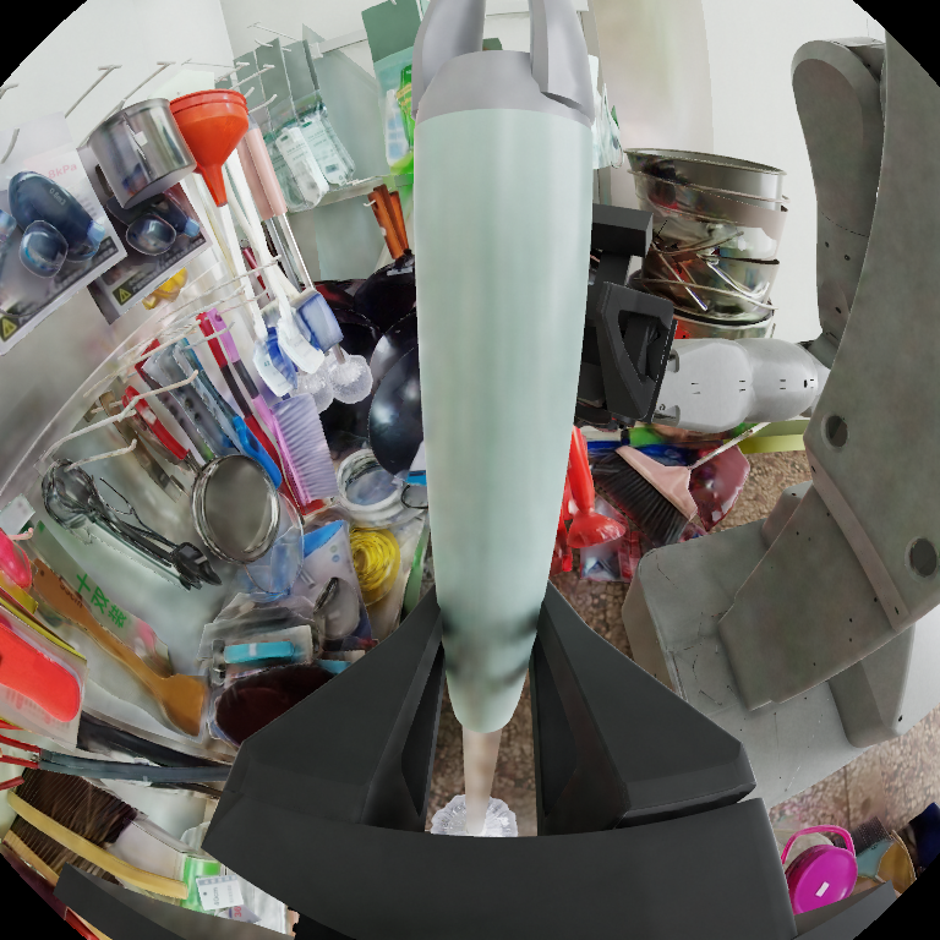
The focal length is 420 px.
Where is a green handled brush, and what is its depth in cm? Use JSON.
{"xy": [536, 239], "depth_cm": 4.5}
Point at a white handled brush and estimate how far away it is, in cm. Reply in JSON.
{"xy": [280, 380], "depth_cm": 63.2}
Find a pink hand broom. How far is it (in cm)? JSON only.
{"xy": [280, 419], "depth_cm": 67.8}
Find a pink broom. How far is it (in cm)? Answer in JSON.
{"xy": [662, 503], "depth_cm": 90.0}
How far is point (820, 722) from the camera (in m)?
0.406
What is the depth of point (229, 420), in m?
0.557
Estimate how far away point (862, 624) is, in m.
0.251
